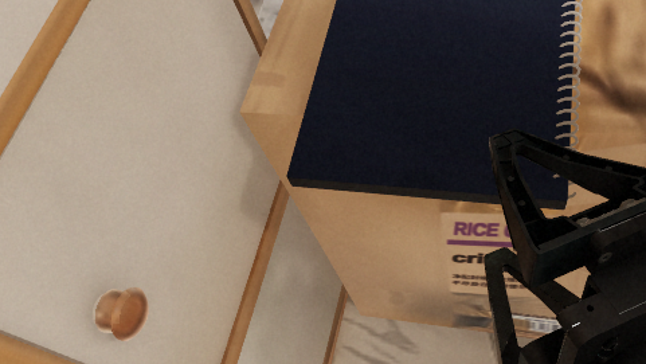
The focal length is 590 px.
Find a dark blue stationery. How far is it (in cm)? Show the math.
Location: (504, 3)
Endpoints: (319, 57), (578, 65)
Size in the image = √((578 - 319)² + (65 - 57)²) = 259 px
Actual size ≈ 15.7 cm
Distance from the camera = focal length × actual size / size in the image = 590 × 15.7 / 259 = 35.8 cm
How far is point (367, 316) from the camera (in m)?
0.736
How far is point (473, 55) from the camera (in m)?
0.356
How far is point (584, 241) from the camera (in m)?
0.196
